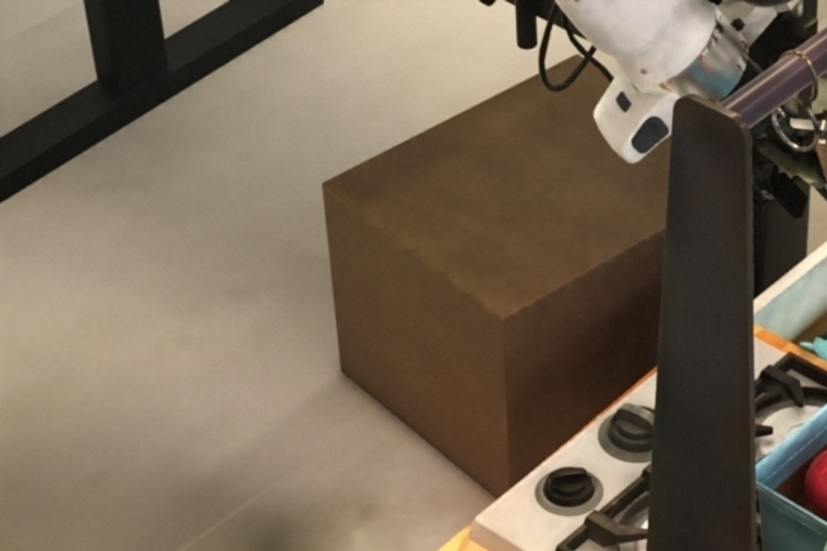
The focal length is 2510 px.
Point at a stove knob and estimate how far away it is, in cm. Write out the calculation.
Position in the image: (574, 492)
Opposite edges: (543, 486), (594, 486)
Size in pixels = 594 - 543 = 51 px
Real size ≈ 3.8 cm
Distance from the camera = focal length × real size / size in pixels = 2510 × 3.8 / 51 = 187.0 cm
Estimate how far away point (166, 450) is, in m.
2.74
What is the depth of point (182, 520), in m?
2.66
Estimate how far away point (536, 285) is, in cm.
252.2
